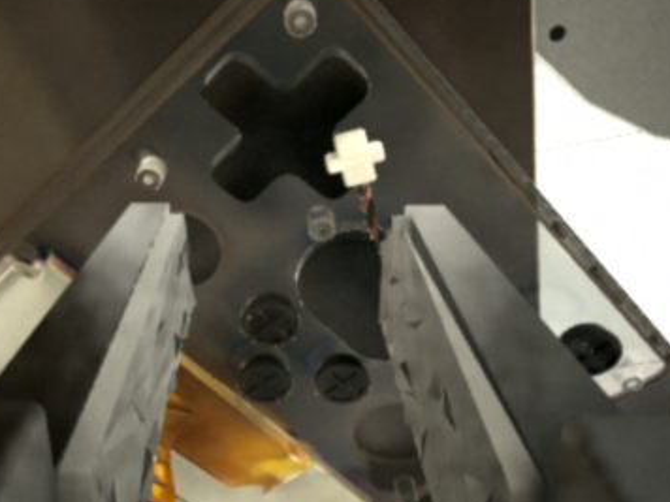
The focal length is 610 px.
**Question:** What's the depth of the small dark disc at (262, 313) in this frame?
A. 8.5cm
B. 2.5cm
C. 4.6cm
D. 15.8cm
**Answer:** A

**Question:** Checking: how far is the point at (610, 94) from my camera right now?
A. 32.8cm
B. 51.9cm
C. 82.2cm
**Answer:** B

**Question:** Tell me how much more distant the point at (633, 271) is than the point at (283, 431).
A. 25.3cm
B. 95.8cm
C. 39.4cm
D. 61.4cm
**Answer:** B

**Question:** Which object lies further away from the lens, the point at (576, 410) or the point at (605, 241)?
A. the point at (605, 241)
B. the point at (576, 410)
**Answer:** A

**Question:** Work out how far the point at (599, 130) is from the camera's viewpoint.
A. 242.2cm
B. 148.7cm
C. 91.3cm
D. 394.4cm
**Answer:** C

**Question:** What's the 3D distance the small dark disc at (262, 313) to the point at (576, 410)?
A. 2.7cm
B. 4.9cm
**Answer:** B

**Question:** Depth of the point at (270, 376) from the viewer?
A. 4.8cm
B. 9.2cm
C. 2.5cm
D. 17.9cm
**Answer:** B

